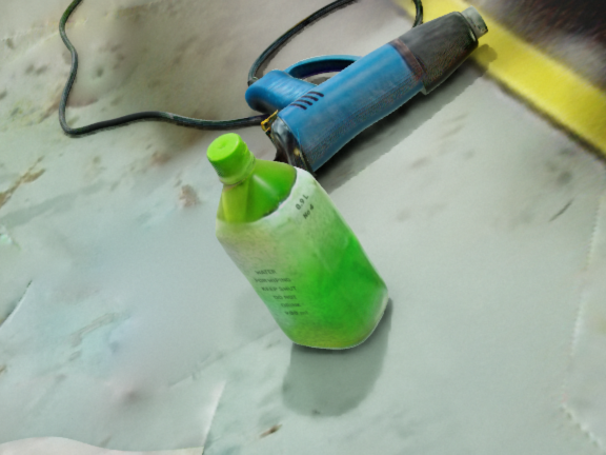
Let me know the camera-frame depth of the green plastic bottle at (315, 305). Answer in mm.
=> 1069 mm.
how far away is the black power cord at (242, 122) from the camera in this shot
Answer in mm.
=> 1423 mm.
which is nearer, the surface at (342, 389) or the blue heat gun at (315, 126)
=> The surface at (342, 389).
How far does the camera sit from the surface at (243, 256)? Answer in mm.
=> 1049 mm.
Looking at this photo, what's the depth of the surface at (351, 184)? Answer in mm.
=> 1263 mm.
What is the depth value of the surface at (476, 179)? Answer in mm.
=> 1181 mm.
